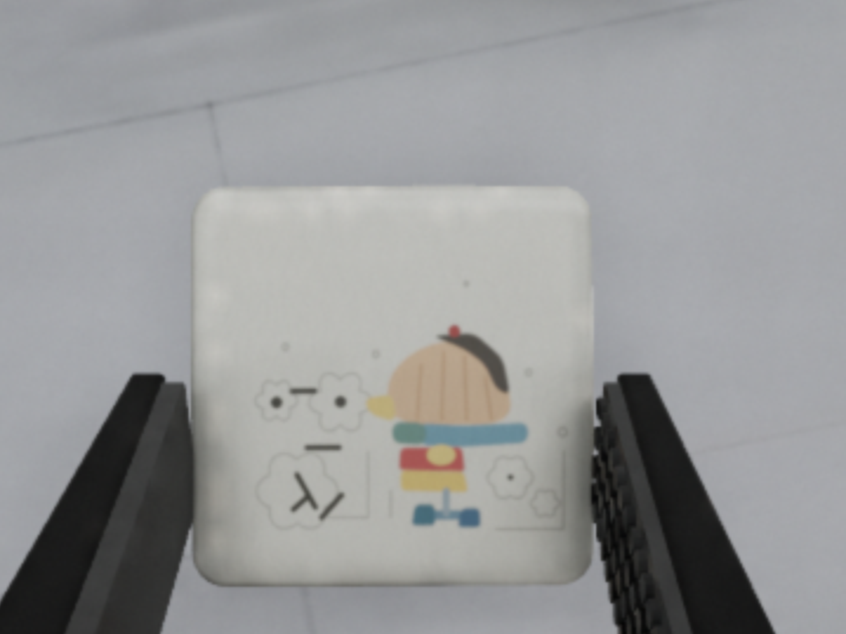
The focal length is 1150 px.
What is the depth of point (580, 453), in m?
0.162
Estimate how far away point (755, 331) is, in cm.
23.8
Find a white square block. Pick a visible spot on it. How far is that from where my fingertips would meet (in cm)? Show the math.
Where the fingertips would meet: pixel (392, 422), depth ≈ 16.6 cm
White square block: pixel (397, 309), depth ≈ 16.2 cm
Forward = object depth - fingertip depth = 16.2 - 16.6 = -0.4 cm
Right of the fingertips ≈ 0.1 cm
Down from the fingertips ≈ -1.6 cm
Distance = sqrt(forward^2 + right^2 + down^2) = sqrt((-0.4)^2 + 0.1^2 + (-1.6)^2) = 1.7 cm
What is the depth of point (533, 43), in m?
0.238
